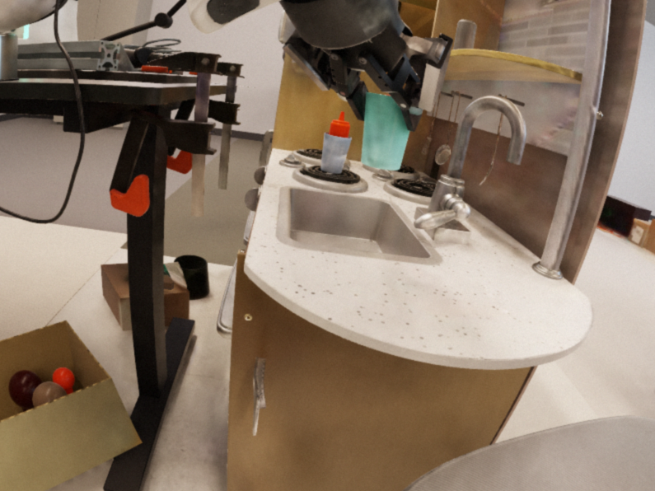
Need depth of the turquoise cup @ 378,119 from the camera. Use centimetres.
About 34.0 centimeters.

Need depth of the faucet handle @ 451,211 from the camera. Use centimetres.
About 48.2 centimeters.

Need depth of the sink basin @ 297,226 from the camera. Use centimetres.
About 63.6 centimeters.

Need depth of the point at 289,147 from the camera. Use centimetres.
About 95.1 centimeters.

Need depth of the point at 315,185 from the camera. Use centimetres.
About 64.6 centimeters.

Need depth of the point at 582,436 from the camera. Use centimetres.
About 29.7 centimeters.

What's the z-distance of the point at 451,175 from the camera in centimetres?
The point at 451,175 sits about 50.9 centimeters away.

